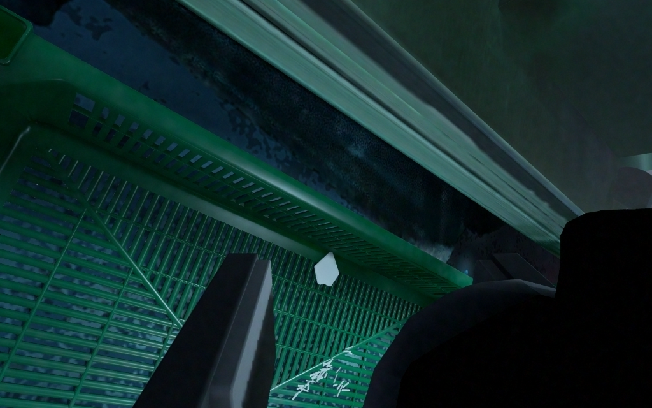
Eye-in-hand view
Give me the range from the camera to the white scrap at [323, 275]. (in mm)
303
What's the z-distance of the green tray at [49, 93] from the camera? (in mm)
169
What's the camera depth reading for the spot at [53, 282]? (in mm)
200
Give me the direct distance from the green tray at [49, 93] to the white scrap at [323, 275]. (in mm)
211
